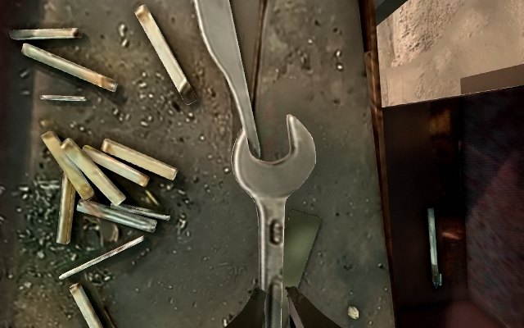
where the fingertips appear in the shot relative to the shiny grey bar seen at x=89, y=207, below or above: Below.
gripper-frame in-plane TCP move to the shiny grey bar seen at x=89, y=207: 125 mm to the left, then 31 mm up.
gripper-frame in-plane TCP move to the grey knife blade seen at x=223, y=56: 32 mm to the left, then 130 mm up.
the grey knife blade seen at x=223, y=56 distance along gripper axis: 59 mm.
